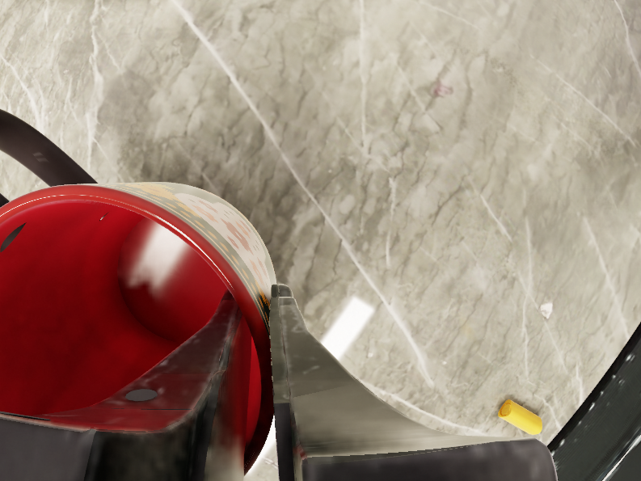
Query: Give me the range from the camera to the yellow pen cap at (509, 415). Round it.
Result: 10 inches from the camera.
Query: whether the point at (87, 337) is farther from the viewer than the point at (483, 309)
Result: No.
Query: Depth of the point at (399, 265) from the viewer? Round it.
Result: 10 inches or so.
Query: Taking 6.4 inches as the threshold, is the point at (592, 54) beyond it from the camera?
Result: Yes.
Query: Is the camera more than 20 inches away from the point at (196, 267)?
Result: No.
